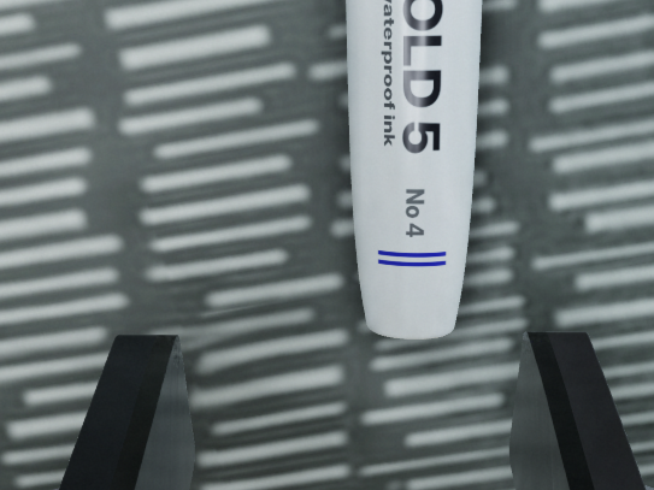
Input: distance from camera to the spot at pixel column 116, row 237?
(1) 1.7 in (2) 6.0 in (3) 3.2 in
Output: 2
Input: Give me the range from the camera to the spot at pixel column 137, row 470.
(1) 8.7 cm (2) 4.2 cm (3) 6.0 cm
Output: 1
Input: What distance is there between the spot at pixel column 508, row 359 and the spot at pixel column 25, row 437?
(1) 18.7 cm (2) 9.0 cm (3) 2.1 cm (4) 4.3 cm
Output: 2
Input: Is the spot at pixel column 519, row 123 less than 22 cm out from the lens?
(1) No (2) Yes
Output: 2
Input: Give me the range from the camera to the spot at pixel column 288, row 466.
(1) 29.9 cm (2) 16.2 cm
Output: 2
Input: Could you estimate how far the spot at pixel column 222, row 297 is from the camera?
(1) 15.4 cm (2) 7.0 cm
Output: 1
